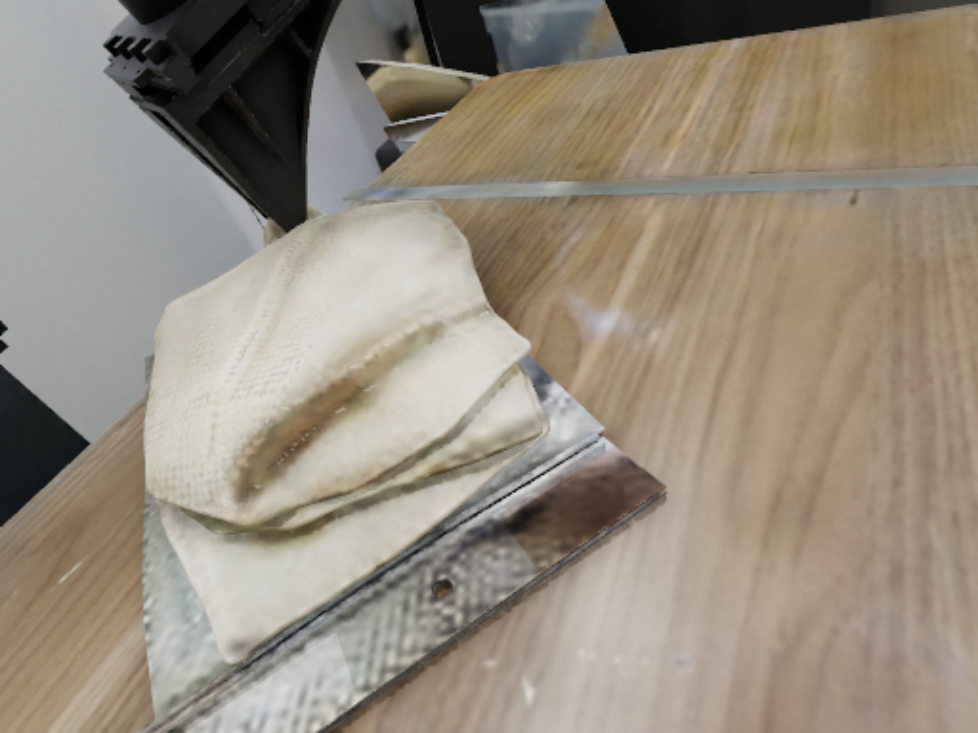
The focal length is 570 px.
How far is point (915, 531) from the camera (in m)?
0.142
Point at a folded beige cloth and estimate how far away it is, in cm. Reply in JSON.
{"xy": [390, 350], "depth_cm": 18.1}
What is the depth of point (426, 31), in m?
1.860
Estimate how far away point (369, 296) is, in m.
0.202
